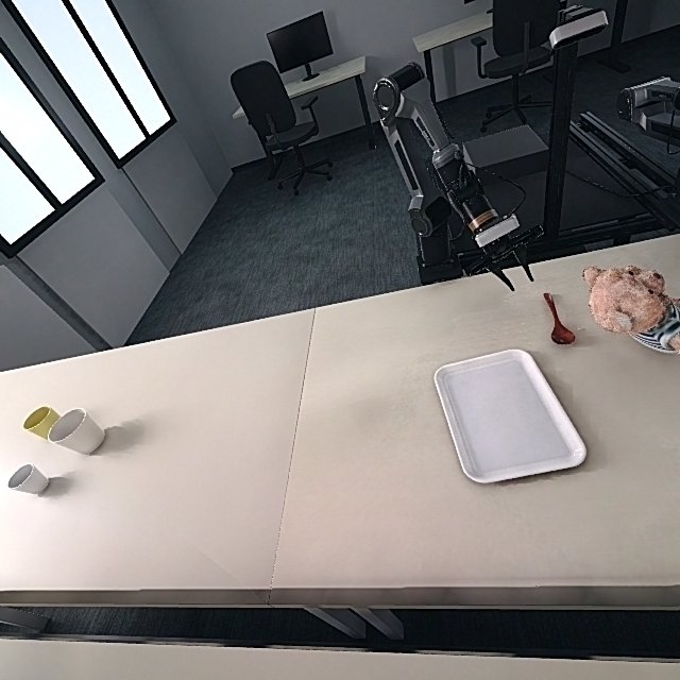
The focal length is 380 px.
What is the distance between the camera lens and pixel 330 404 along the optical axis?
0.837m

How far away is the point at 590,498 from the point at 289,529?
1.589 feet

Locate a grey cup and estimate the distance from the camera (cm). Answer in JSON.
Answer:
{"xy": [29, 477], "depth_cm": 88.0}

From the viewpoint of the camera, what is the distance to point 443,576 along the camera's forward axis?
1.808 feet

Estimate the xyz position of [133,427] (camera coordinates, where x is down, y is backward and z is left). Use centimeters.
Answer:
(22.7, -97.9, 53.6)

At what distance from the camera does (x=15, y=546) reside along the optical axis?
82.4cm

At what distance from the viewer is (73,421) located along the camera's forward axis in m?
0.979

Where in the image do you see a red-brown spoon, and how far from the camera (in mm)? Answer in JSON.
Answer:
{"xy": [568, 337], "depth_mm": 761}

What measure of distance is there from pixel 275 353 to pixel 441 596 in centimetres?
66.2

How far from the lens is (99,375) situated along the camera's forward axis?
1.199 metres

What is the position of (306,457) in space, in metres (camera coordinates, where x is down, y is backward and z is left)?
(0.236, -0.760, 0.067)

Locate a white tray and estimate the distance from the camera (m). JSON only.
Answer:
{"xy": [529, 440], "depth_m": 0.647}

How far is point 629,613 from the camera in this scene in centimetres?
100.7

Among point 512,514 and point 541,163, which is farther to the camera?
point 541,163

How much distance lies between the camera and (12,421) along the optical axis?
3.827 ft

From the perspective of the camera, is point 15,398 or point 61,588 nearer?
point 61,588

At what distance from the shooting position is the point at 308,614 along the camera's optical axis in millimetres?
1227

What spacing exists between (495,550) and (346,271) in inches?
85.17

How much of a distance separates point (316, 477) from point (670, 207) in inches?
40.88

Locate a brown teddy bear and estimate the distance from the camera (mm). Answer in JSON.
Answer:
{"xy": [634, 298], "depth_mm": 588}
